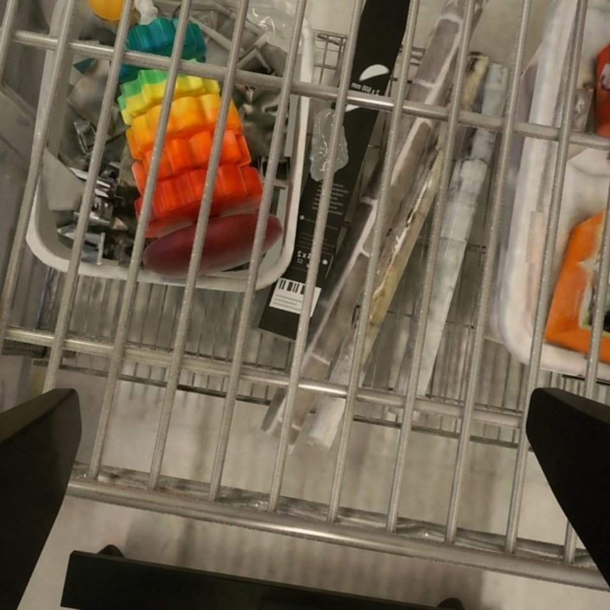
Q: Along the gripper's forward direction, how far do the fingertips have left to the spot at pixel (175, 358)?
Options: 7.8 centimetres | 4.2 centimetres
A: 7.8 centimetres
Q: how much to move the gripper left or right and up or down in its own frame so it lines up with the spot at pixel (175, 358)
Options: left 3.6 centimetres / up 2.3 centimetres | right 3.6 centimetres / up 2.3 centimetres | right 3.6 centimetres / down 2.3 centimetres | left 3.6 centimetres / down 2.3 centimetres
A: left 3.6 centimetres / down 2.3 centimetres
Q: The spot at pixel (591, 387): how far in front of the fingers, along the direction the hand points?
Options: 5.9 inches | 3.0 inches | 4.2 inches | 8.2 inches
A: 3.0 inches
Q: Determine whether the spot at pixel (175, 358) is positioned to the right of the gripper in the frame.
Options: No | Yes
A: No
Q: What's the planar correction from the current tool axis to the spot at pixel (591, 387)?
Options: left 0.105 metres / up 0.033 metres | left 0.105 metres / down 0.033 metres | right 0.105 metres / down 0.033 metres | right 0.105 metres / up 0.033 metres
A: right 0.105 metres / down 0.033 metres
